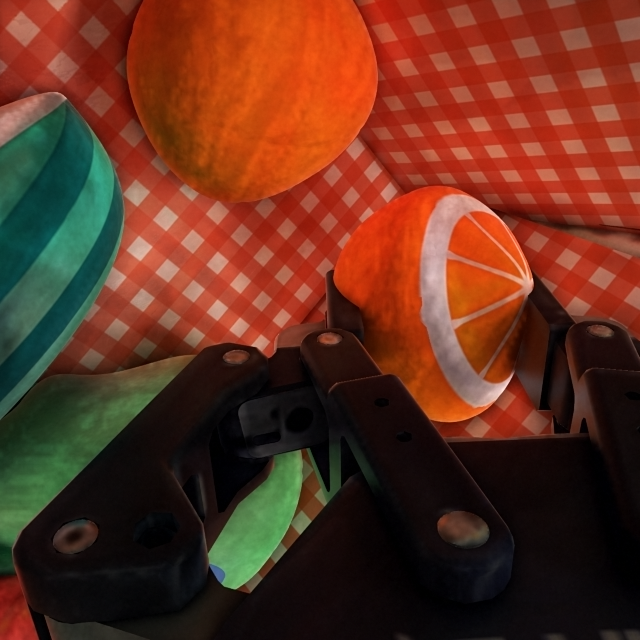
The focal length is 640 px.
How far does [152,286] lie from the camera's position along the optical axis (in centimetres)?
17.7

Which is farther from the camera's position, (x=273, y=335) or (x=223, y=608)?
(x=273, y=335)

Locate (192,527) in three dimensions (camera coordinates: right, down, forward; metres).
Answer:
(-0.016, 0.027, 0.082)

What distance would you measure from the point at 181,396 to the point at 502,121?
105 millimetres

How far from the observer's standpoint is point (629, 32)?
4.70 inches

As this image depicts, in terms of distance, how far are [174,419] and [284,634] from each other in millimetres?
42

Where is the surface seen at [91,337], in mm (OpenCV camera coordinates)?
(-62, 5, 174)

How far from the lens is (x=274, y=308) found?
7.97 inches

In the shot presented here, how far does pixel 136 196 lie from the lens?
0.540ft

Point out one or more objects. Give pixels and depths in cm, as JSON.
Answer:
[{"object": "plush orange", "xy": [458, 343], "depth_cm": 13.9}]

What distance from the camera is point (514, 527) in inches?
3.27

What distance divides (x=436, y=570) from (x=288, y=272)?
0.450 feet

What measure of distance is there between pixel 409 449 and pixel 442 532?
0.051 feet

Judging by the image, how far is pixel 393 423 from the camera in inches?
3.67

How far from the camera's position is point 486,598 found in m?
0.072

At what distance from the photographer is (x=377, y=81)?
0.145 meters

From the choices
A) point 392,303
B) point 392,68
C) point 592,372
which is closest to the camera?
point 592,372

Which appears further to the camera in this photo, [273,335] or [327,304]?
[273,335]
